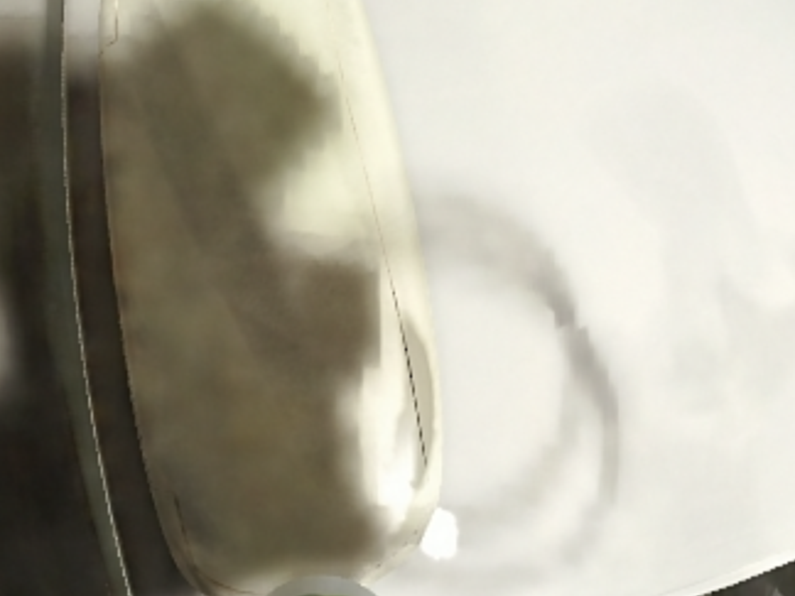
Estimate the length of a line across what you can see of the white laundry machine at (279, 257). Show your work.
Physical span ≈ 12.6 cm
Opposite edges: (115, 283), (419, 236)
Span in pixels = √((419 − 115)² + (283 − 236)²) = 308 px
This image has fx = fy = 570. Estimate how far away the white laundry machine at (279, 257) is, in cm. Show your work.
Distance = focal length × physical span / span in pixels = 570 × 12.6 / 308 = 23.3 cm
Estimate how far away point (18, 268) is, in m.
0.237
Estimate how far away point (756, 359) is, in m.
0.229
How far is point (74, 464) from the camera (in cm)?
24.4
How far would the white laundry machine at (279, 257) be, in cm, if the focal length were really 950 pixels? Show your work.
Distance = focal length × physical span / span in pixels = 950 × 12.6 / 308 = 38.9 cm
